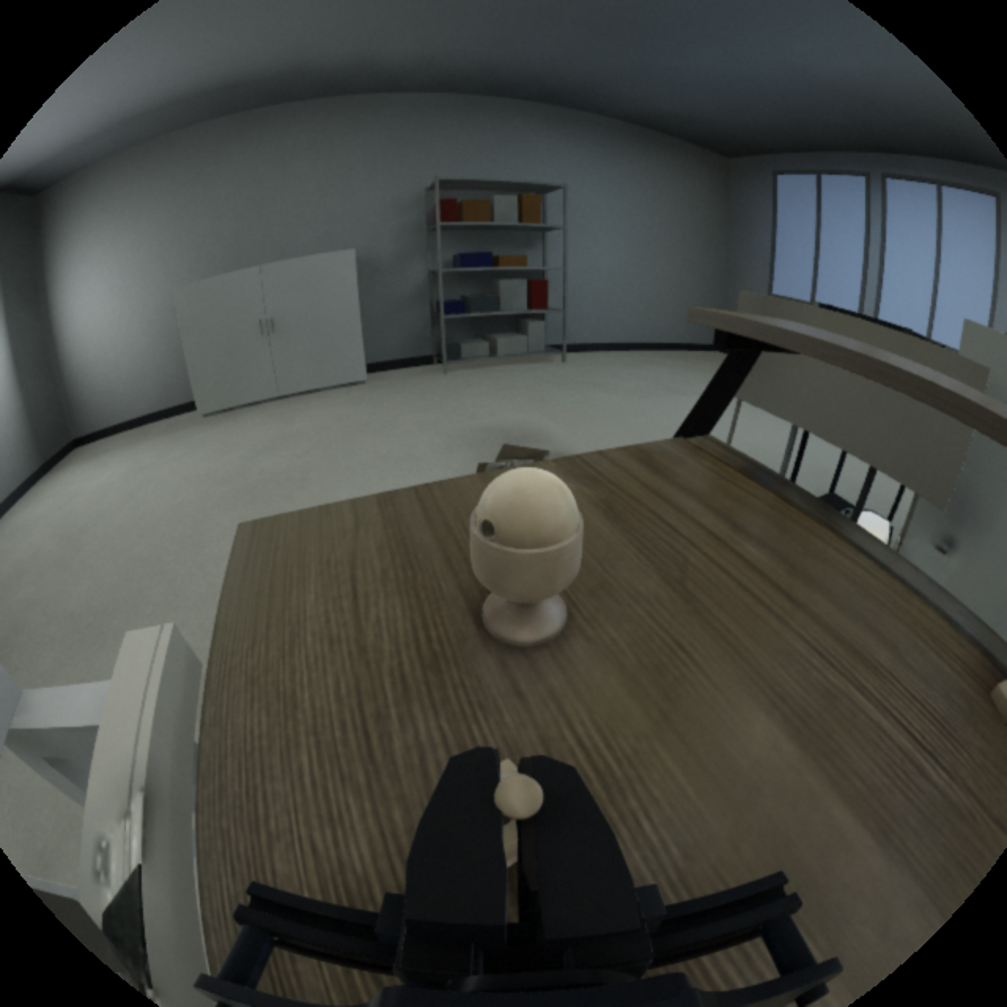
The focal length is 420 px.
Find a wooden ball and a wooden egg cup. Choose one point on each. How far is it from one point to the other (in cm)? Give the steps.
Wooden ball: at (504, 512), depth: about 15.4 cm
Wooden egg cup: at (521, 614), depth: about 18.7 cm
Offset across the image: about 4.8 cm
Depth offset = 18.7 - 15.4 = 3.3 cm
Straight-line distance = sqrt(offset across the image^2 + depth offset^2) = sqrt(4.8^2 + 3.3^2) = 5.8 cm
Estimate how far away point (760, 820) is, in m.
0.101
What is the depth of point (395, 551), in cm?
24.7
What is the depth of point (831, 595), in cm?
19.5
